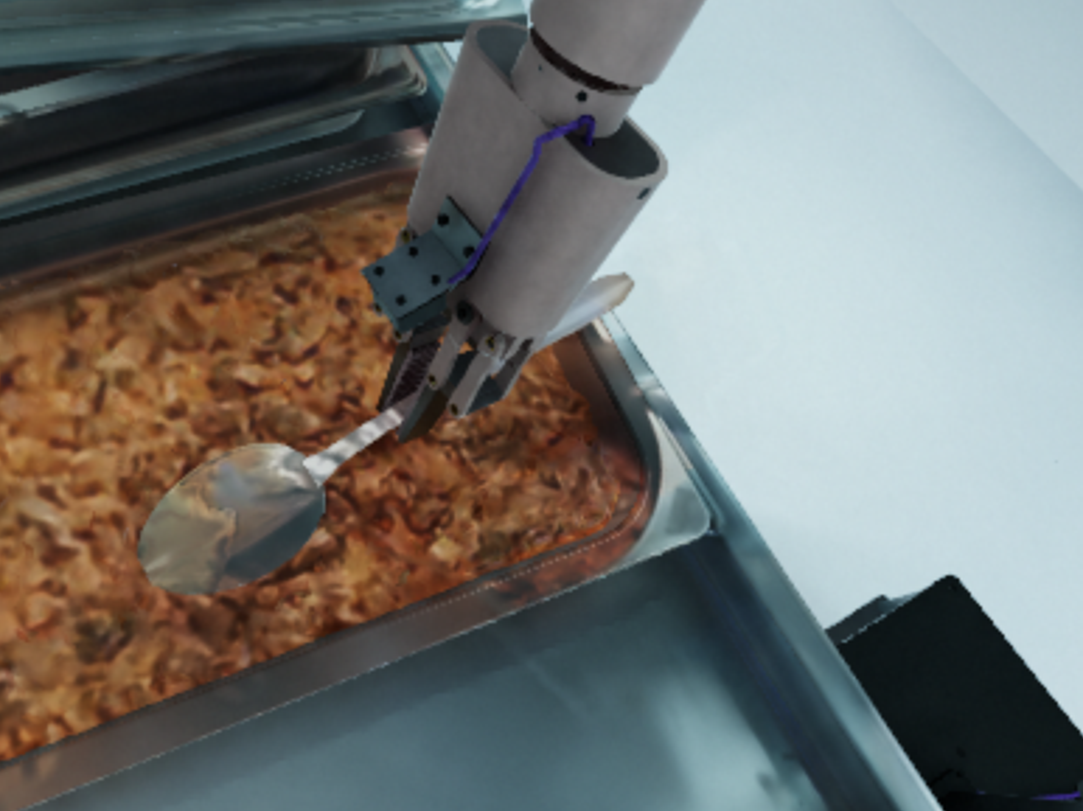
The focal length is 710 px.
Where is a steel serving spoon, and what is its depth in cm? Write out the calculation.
Pixel: (281, 509)
Edges: (261, 443), (309, 538)
Size in pixels = sqrt((309 - 261)**2 + (538 - 443)**2) = 106 px
True size ~ 6.0 cm
Depth = focal length * true size / size in pixels = 710 * 6.0 / 106 = 40.2 cm
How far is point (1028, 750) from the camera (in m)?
0.982
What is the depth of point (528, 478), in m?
0.425
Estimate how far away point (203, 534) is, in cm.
37.7
